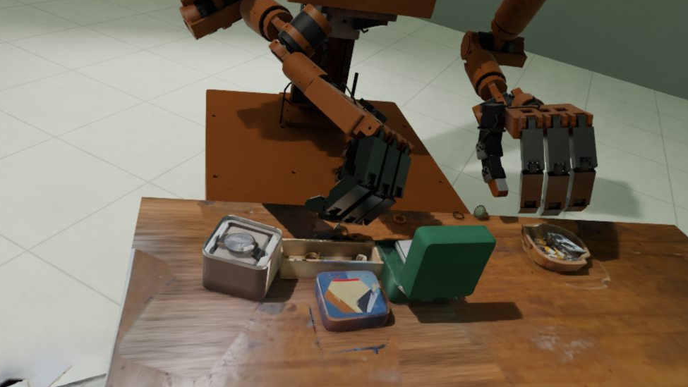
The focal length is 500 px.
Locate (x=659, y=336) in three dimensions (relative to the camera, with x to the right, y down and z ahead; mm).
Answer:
(479, 218, 759)

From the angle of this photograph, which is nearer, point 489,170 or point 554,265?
point 554,265

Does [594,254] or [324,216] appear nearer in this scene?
[324,216]

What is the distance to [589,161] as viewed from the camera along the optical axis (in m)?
0.77

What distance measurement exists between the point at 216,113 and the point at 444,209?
2.106 feet

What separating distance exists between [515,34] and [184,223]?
0.90 meters

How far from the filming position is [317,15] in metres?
0.88

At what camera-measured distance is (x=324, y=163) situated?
119.8 cm

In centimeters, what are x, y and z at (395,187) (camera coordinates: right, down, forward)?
(7.6, -0.9, 73.6)

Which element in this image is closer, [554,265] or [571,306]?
[571,306]

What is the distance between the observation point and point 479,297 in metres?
0.76

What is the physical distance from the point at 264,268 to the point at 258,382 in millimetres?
139

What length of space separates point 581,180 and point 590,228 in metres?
0.26

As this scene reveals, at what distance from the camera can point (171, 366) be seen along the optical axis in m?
0.57

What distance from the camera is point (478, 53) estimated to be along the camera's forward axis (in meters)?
1.20

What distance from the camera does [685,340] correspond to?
30.00 inches

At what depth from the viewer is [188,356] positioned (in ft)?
1.92
